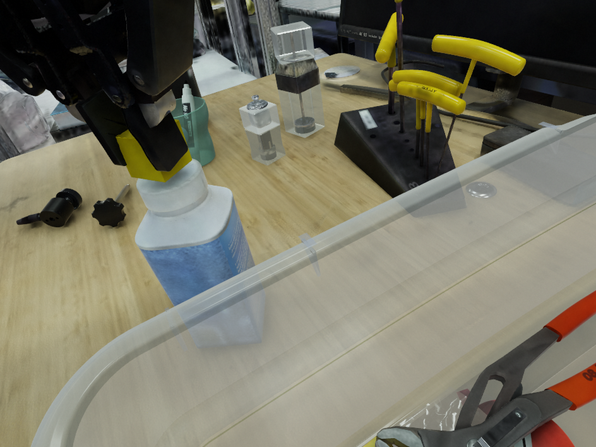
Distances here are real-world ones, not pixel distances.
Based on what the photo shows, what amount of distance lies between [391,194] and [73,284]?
350 mm

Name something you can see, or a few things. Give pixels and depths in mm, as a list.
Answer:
- light grey disc (343, 72): 764 mm
- tall clear container (303, 97): 526 mm
- orange handled pliers (589, 383): 214 mm
- small yellow hex key (405, 89): 359 mm
- small clear container (259, 131): 479 mm

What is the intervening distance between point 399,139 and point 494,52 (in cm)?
16.6

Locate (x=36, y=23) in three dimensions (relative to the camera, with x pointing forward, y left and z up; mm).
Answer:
(151, 107, 82)

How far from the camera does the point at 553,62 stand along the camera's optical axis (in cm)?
41.2

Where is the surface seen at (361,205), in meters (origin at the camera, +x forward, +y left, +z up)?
(0.411, -0.072, 0.021)

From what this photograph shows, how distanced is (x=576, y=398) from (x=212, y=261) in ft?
0.745

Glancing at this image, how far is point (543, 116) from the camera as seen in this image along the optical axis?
504 millimetres

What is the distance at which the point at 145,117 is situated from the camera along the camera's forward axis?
17.2cm

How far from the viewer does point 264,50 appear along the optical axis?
889 mm

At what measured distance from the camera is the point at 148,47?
0.437 ft

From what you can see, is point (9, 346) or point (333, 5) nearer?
point (9, 346)

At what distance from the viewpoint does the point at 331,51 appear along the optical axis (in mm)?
1515

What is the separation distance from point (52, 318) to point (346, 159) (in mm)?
372

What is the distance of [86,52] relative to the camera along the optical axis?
14.6 centimetres

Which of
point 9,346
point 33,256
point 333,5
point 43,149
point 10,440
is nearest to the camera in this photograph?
point 10,440

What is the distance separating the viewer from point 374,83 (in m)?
0.702

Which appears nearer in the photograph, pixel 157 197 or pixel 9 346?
pixel 157 197
